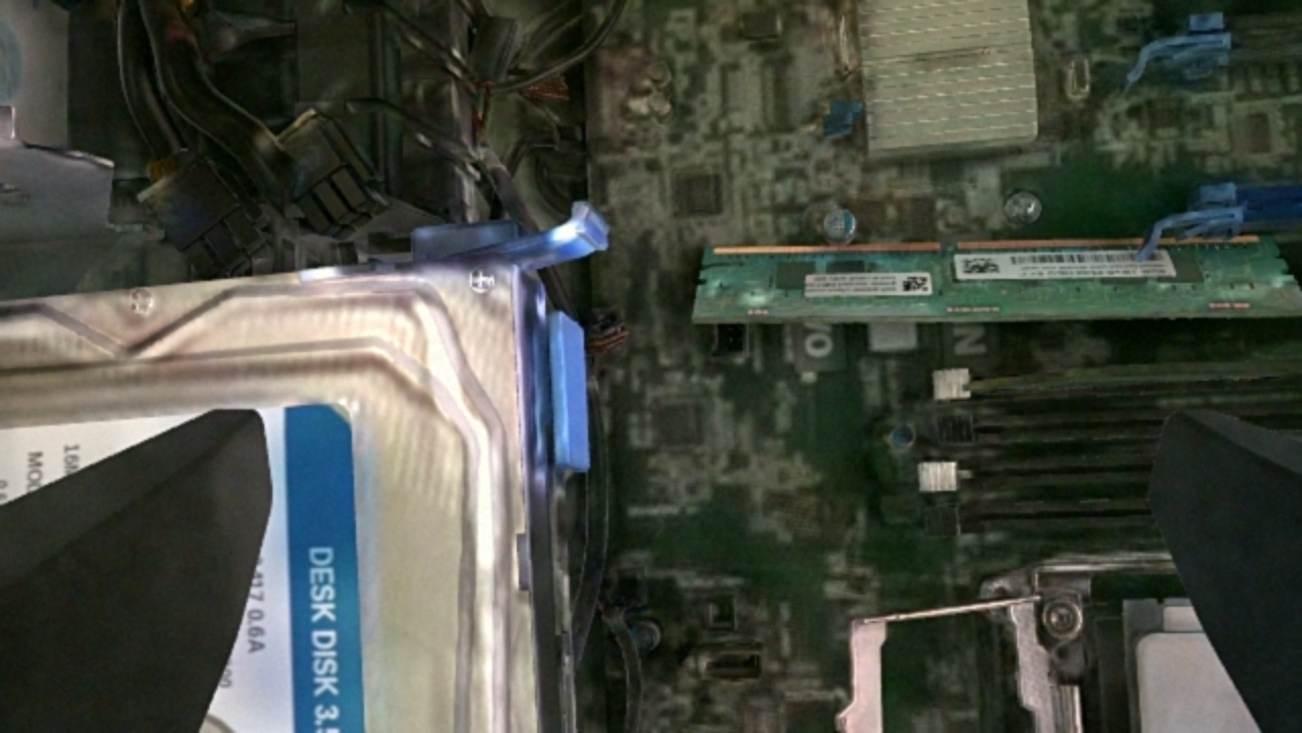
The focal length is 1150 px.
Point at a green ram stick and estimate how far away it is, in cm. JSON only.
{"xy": [857, 282], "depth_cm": 26.9}
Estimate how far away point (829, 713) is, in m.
0.274
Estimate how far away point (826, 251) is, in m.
0.283
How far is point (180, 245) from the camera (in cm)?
21.3
